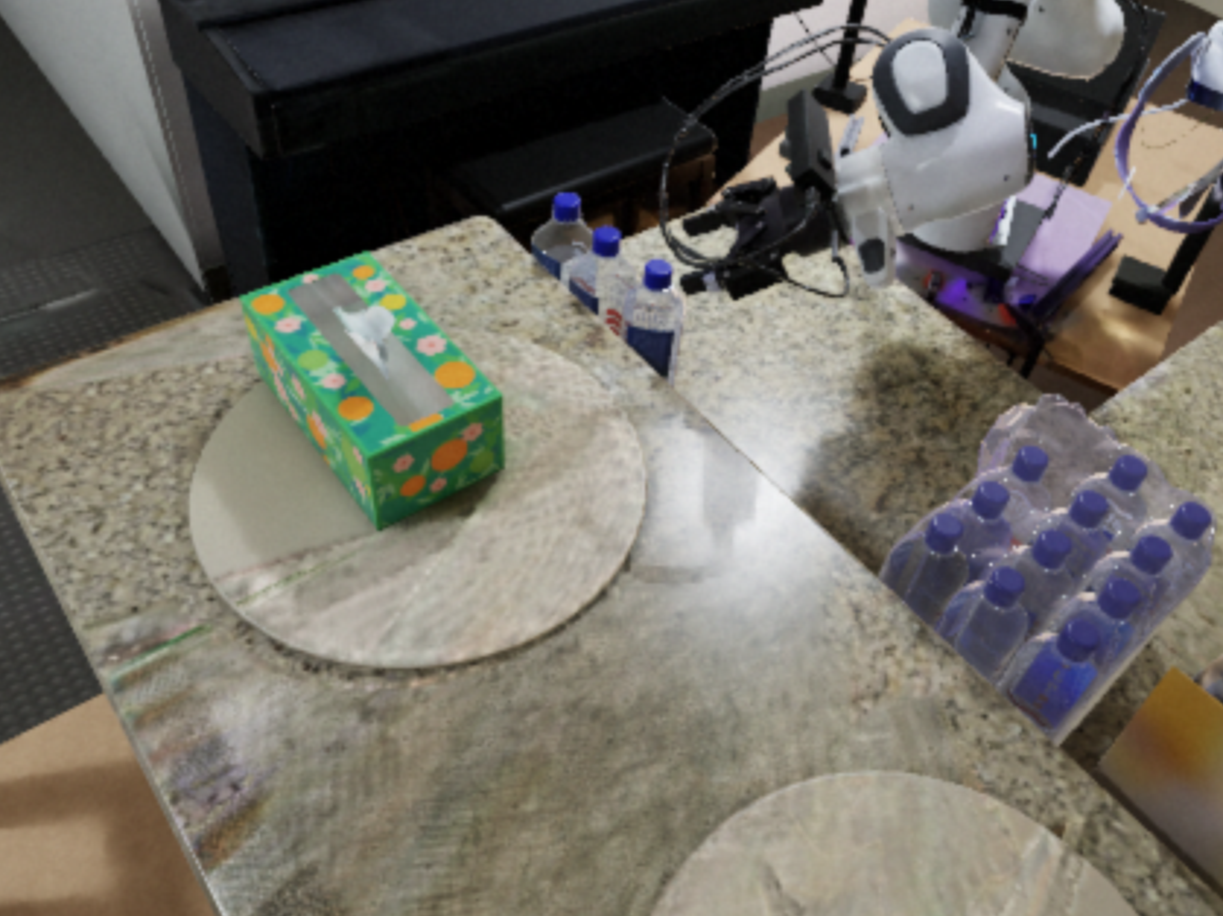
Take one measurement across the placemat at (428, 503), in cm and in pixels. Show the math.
True size ≈ 37.3 cm
Endpoints: (204, 572), (639, 439)
Size in the image = √((639 − 204)² + (572 − 439)²) = 455 px
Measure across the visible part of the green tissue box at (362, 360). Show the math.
True size ≈ 24.4 cm
Endpoints: (297, 275), (460, 489)
Size in the image = √((460 − 297)² + (489 − 275)²) = 269 px
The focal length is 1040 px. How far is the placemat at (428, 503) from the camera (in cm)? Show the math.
Distance from the camera = focal length × true size ÷ size in the image = 1040 × 37.3 ÷ 455 = 85.3 cm
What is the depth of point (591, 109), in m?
2.330
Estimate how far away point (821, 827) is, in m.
0.718
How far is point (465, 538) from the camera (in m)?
0.855
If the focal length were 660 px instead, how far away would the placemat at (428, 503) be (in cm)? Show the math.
Distance from the camera = focal length × true size ÷ size in the image = 660 × 37.3 ÷ 455 = 54.1 cm
